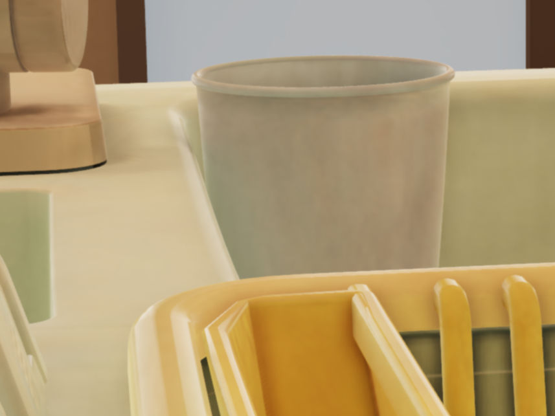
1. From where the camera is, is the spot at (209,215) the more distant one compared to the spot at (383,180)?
no
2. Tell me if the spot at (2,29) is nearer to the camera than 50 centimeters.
yes
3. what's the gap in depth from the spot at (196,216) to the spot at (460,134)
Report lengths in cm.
Something like 14.3 centimeters.
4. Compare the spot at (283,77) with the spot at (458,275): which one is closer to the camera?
The spot at (458,275).
